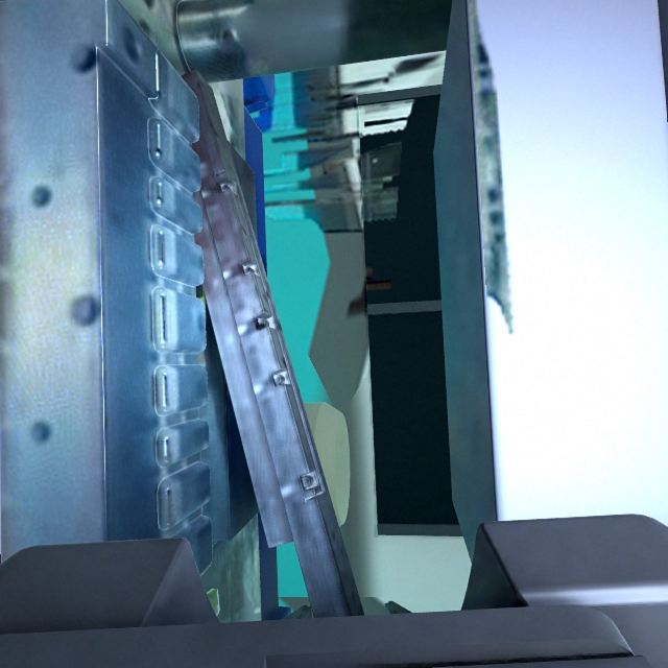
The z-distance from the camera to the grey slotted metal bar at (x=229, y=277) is 16.8 centimeters.
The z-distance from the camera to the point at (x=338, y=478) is 74.0 centimeters.
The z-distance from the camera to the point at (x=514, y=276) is 10.2 centimeters.
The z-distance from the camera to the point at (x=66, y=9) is 12.3 centimeters.
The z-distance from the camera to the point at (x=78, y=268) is 11.9 centimeters.
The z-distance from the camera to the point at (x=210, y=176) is 17.7 centimeters.
